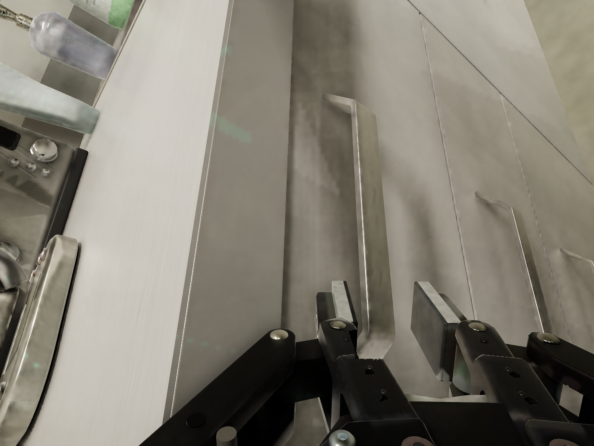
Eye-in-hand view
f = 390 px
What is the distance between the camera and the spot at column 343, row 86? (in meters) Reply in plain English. I'd say 0.272 metres.
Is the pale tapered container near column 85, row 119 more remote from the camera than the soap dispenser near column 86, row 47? no
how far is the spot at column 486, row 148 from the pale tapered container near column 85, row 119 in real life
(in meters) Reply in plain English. Looks like 0.554 metres.
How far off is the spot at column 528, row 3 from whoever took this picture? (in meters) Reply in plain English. I'd say 1.124 metres.
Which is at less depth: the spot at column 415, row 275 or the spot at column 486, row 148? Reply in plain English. The spot at column 415, row 275 is nearer.
